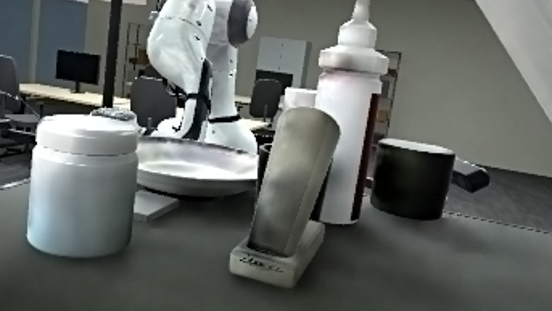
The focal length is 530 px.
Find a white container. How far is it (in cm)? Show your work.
Pixel: (98, 181)
Opposite edges: (77, 257), (89, 116)
Size in pixels = sqrt((89 - 77)^2 + (257 - 116)^2) = 142 px
Physical size: about 8.2 cm
Depth = focal length * physical size / size in pixels = 530 * 8.2 / 142 = 30.6 cm
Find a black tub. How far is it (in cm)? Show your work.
Pixel: (399, 174)
Opposite edges: (404, 217), (417, 143)
Size in pixels = sqrt((417 - 404)^2 + (217 - 143)^2) = 75 px
Physical size: about 6.5 cm
Depth = focal length * physical size / size in pixels = 530 * 6.5 / 75 = 45.9 cm
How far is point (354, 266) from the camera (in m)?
0.330
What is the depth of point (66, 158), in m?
0.283
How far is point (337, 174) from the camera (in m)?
0.404
